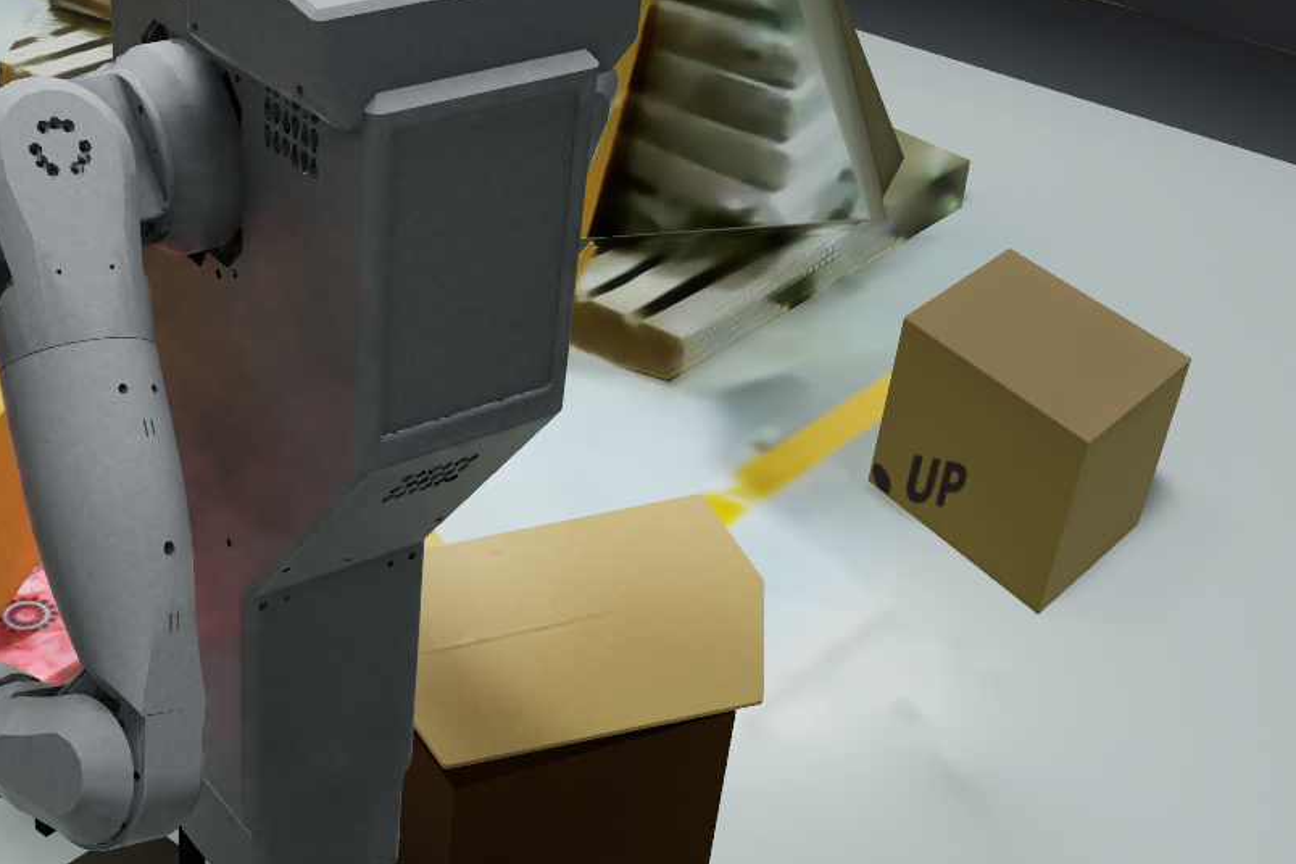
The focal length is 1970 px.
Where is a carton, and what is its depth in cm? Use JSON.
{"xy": [990, 403], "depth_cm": 341.8}
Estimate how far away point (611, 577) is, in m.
2.43
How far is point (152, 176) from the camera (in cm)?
141.6
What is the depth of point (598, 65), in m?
1.33
